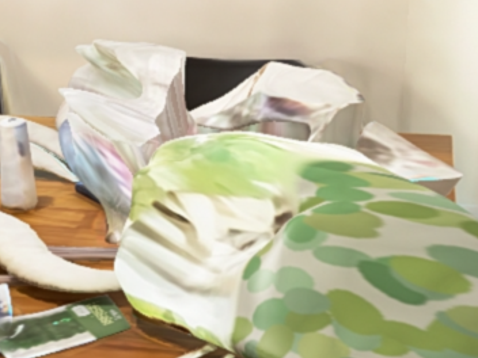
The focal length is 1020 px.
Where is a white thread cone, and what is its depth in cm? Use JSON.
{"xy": [22, 201], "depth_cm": 132.4}
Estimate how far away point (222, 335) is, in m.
0.949
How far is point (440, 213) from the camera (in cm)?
102.5
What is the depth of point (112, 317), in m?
1.048
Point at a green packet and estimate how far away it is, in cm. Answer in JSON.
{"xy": [107, 322], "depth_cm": 104.0}
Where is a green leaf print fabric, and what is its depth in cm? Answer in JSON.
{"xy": [357, 263], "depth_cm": 96.0}
